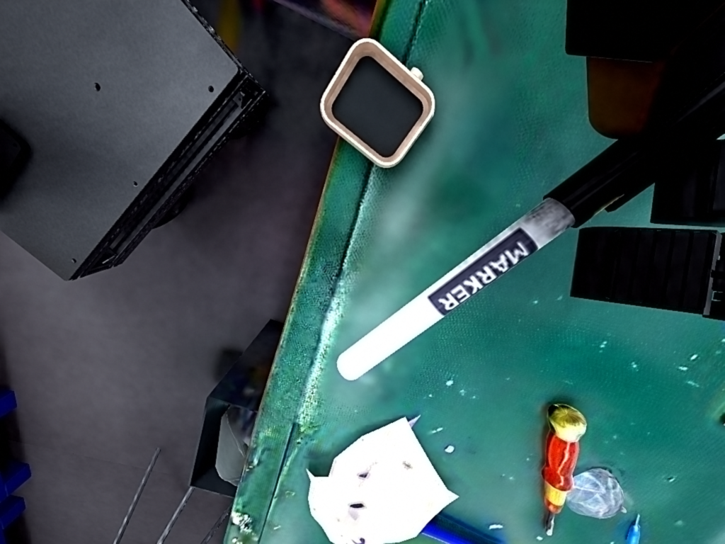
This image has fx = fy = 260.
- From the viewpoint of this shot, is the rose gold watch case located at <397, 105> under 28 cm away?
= Yes
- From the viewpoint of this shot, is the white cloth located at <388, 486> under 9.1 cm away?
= No
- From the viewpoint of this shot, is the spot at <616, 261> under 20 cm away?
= Yes
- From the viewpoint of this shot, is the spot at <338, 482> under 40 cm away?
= Yes
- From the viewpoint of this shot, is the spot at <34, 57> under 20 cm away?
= No
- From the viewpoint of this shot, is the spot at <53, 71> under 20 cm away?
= No
